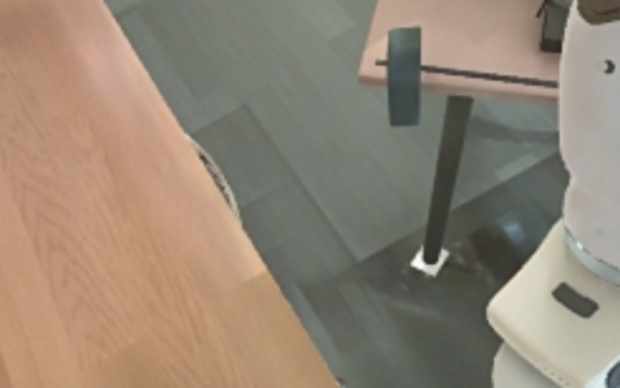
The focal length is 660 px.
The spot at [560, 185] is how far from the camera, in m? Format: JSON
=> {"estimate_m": 1.51}
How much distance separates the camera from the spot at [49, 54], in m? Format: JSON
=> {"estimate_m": 0.59}
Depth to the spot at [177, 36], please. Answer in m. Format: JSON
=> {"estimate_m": 1.80}
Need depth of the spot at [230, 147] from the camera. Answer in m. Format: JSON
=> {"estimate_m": 1.61}
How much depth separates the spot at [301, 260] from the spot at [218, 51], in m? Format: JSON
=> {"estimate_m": 0.31}
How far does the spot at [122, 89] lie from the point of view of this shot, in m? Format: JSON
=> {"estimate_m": 0.56}
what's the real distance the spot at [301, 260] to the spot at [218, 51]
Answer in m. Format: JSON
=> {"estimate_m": 0.65}
